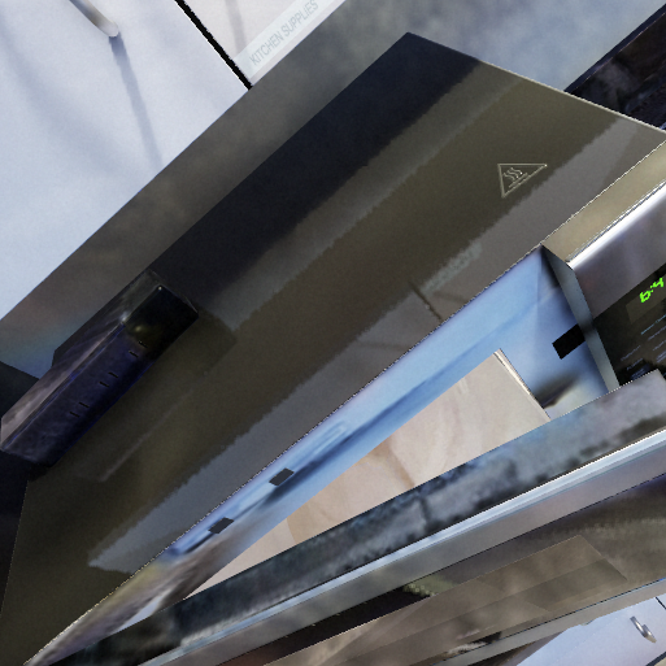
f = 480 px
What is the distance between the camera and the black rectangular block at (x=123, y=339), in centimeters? About 49.8 cm
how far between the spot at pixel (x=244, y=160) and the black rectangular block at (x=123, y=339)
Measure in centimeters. About 34.1 cm
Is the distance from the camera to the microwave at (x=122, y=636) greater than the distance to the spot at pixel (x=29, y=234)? No
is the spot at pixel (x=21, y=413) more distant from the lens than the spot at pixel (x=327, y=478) Yes
